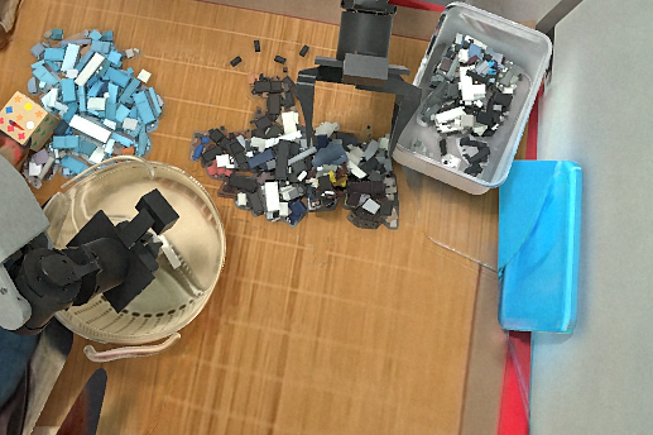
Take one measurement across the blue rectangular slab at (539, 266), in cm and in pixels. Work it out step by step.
Actual size ~ 21.2 cm
Endpoints: (538, 331), (541, 160)
Apparent size = sqrt((541 - 538)**2 + (331 - 160)**2) = 171 px
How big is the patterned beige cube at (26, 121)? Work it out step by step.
Actual size ~ 7.4 cm
Endpoints: (4, 106), (49, 138)
Apparent size = sqrt((49 - 4)**2 + (138 - 106)**2) = 55 px
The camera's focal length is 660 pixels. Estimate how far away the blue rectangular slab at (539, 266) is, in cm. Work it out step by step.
Depth = focal length * actual size / apparent size = 660 * 21.2 / 171 = 81.8 cm
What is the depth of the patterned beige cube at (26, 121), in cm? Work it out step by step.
Depth = focal length * actual size / apparent size = 660 * 7.4 / 55 = 88.8 cm
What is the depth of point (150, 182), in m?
0.933
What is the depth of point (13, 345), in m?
0.783
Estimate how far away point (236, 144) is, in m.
0.936
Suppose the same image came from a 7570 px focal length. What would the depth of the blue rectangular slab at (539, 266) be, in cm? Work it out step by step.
Depth = focal length * actual size / apparent size = 7570 * 21.2 / 171 = 938.5 cm
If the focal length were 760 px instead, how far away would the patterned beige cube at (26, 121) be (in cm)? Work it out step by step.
Depth = focal length * actual size / apparent size = 760 * 7.4 / 55 = 102.3 cm
